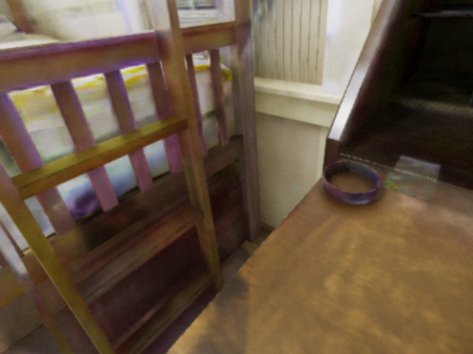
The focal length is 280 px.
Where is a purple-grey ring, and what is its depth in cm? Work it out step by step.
Position in the image: (338, 194)
Edge pixels: (322, 179), (380, 185)
Span in pixels = sqrt((380 - 322)^2 + (185 - 179)^2) = 58 px
Physical span ≈ 5.9 cm
Depth = focal length * physical span / span in pixels = 280 * 5.9 / 58 = 28.5 cm
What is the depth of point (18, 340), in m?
0.63
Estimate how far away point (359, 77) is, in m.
0.34
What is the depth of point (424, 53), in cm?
64.3
